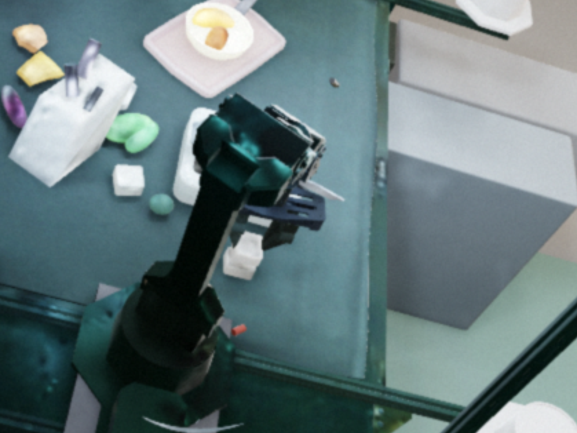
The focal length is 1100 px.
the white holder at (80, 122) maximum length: 0.19 m
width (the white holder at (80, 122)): 0.11 m
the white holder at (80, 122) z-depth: 1.53 m
